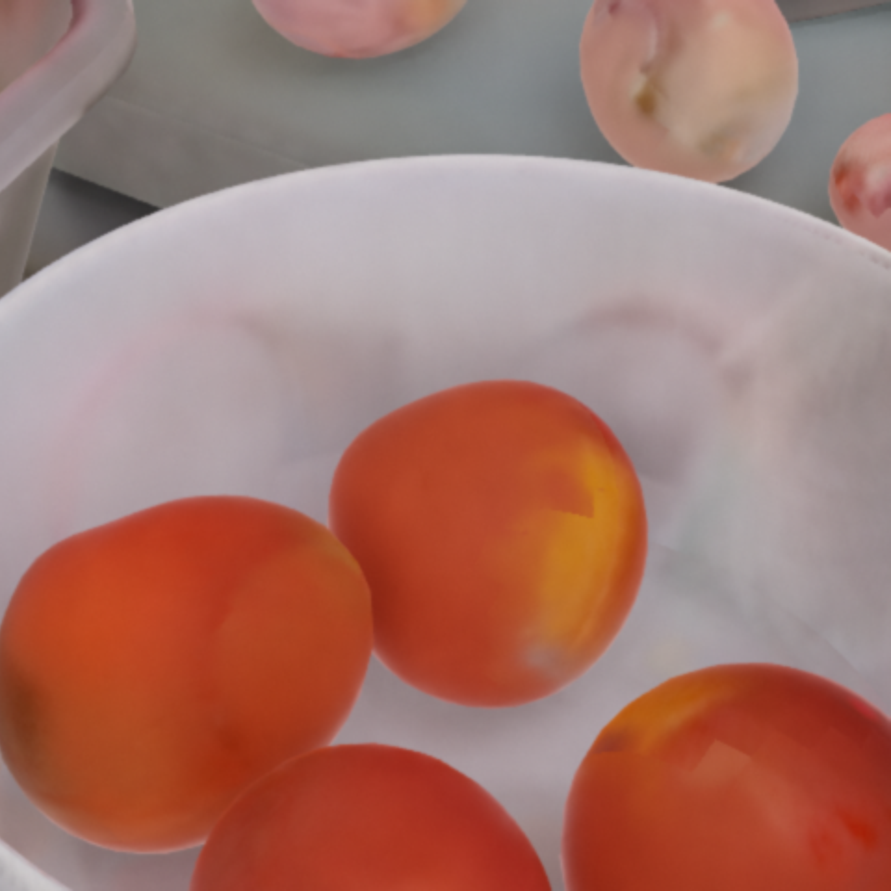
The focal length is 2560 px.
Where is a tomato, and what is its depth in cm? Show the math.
Position in the image: (533, 503)
Opposite edges: (442, 390), (551, 694)
Size in pixels = √((551 − 442)² + (694 − 390)²) = 323 px
Physical size ≈ 5.4 cm
Depth = focal length × physical size / size in pixels = 2560 × 5.4 / 323 = 42.8 cm
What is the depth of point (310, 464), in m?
0.47
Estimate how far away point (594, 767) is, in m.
0.38
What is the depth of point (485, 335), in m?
0.46
